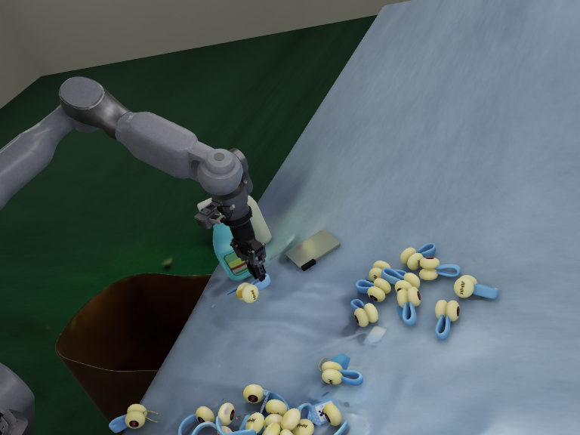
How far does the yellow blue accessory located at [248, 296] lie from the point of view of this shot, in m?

1.58m.

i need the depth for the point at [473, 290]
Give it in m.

1.45m.

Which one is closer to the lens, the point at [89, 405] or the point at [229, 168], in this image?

The point at [229, 168].

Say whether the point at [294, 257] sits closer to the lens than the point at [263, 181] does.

Yes.

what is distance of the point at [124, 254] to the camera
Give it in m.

3.47m.

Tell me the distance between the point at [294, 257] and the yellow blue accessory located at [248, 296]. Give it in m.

0.24m.

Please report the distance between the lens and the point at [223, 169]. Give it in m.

1.43m.

